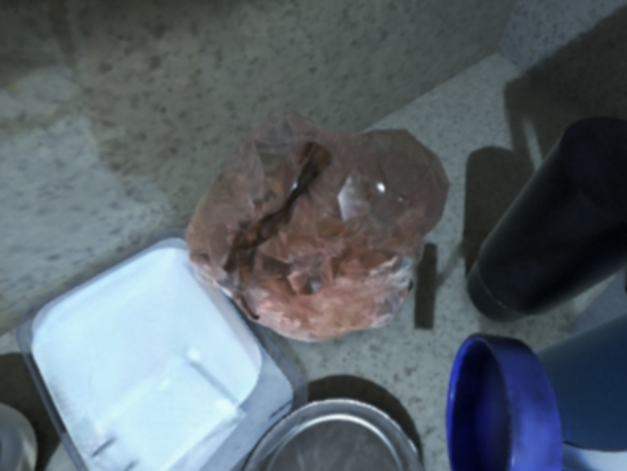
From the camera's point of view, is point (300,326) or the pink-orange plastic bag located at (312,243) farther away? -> Point (300,326)
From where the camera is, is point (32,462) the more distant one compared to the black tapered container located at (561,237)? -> Yep
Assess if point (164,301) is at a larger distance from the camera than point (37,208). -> Yep
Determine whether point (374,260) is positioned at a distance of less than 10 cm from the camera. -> Nope
